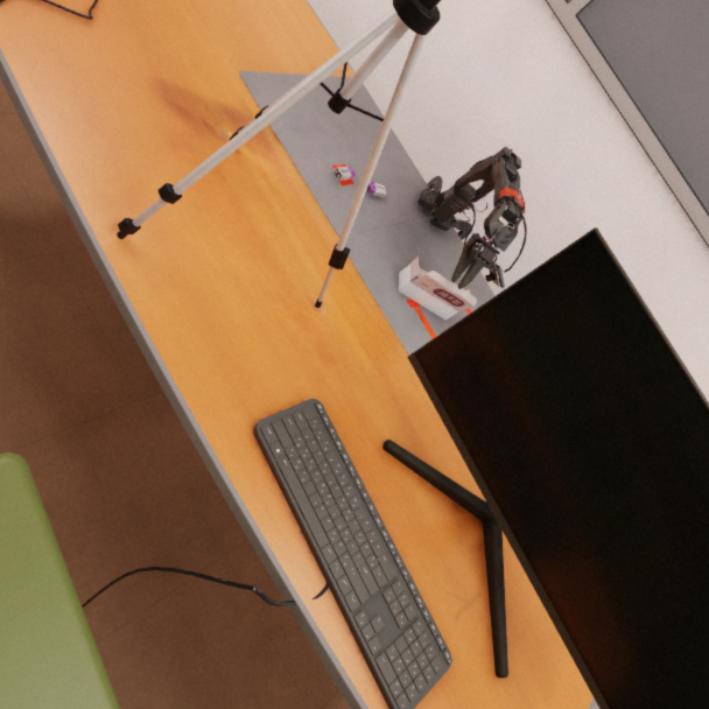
camera-to-white open box near (432, 295) minus camera-to-keyboard near (394, 653), in cm?
Answer: 38.0 cm
How do the spot at (27, 345) and the monitor near (706, 568) compare, which is closer to the camera?
Answer: the monitor near (706, 568)
What is the depth value of the spot at (155, 106), in cm?
Answer: 100.0 cm
What distance separates the spot at (584, 404) from the camera, in cm?
Answer: 78.0 cm
Could you estimate how far the spot at (255, 85) is from the camera, in cm?
Answer: 119.3 cm
